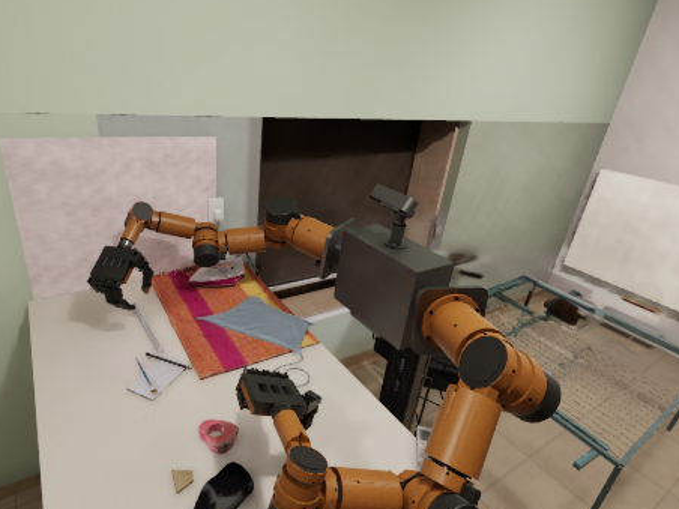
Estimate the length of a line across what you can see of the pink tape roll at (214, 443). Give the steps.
Actual size ≈ 10.2 cm
Edge pixels: (198, 431), (235, 441)
Apparent size = √((235 − 198)² + (441 − 431)²) = 38 px
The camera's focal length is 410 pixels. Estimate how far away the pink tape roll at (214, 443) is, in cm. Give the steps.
Distance = focal length × actual size / apparent size = 410 × 10.2 / 38 = 110.1 cm
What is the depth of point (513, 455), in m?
2.36
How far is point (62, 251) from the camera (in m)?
1.59
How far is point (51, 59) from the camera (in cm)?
134.0
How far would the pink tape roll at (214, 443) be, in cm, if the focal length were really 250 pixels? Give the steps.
Distance = focal length × actual size / apparent size = 250 × 10.2 / 38 = 67.1 cm
